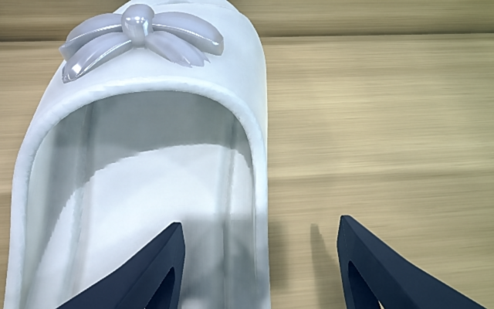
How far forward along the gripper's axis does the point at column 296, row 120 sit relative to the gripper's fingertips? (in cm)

About 9.2 cm

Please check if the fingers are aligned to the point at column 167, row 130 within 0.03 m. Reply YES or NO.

NO

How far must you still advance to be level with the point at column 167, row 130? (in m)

About 0.051 m

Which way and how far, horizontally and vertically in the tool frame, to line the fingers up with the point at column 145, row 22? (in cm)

Left: 3.8 cm, up: 6.5 cm

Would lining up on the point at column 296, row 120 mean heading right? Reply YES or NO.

YES

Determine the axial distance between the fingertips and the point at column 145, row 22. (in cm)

About 2.5 cm

